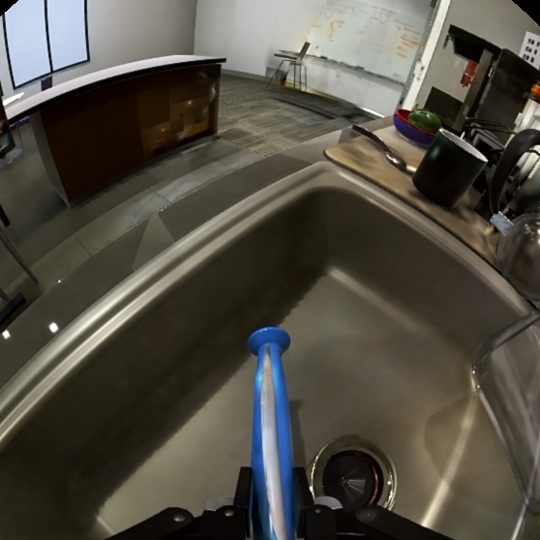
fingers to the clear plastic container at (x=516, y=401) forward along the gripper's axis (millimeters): 29
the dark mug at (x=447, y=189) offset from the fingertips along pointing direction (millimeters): 141
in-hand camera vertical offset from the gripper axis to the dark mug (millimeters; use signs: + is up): +265
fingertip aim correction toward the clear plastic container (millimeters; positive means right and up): +223, +9
